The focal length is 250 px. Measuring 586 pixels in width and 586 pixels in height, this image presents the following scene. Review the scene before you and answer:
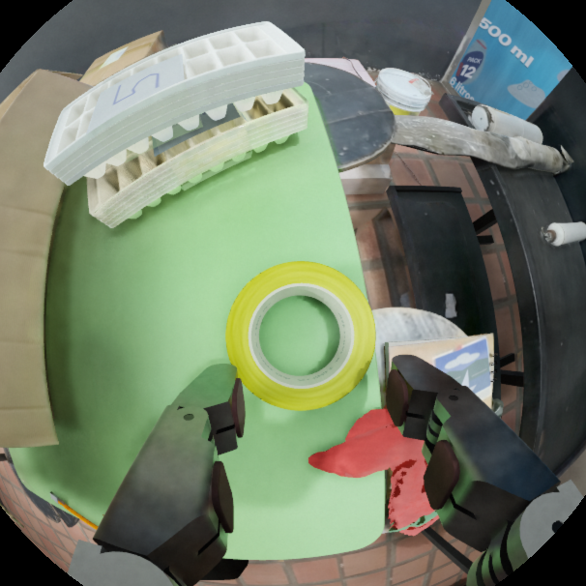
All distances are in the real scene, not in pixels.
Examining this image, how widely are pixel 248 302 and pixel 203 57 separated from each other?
221 mm

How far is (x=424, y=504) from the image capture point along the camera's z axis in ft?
0.615

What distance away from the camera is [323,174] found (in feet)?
0.813

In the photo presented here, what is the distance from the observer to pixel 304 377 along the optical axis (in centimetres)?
20.4

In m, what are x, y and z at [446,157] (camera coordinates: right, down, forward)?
(0.859, -0.752, 1.059)

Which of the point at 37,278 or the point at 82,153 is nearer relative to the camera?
the point at 82,153

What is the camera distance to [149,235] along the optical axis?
0.236 meters

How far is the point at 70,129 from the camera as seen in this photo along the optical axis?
0.129 meters

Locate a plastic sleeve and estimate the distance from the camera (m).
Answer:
(495, 152), 0.297 m

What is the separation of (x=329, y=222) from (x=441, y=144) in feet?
0.929

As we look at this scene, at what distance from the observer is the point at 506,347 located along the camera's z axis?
0.888 metres

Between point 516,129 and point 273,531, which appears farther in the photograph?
point 516,129

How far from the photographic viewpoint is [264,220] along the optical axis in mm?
238

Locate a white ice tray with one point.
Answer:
(274,44)

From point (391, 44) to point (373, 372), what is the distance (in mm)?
1925

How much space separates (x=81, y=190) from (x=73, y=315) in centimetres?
18.7

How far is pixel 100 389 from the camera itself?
0.206 meters

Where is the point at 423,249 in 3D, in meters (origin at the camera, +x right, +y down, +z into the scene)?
(0.440, -0.144, 0.755)

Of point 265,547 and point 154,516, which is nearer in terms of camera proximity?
point 154,516
